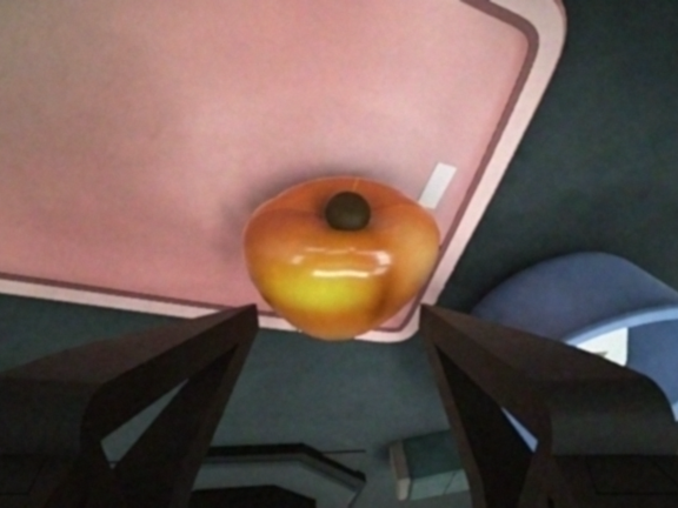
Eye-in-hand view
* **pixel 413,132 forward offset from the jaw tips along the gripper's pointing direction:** 1.4cm
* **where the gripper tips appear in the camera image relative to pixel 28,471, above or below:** above
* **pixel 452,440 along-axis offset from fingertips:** 7.8cm
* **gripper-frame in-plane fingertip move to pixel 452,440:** 7.5cm right, then 16.4cm down
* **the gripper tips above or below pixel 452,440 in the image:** above
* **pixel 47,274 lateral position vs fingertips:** 10.2cm left
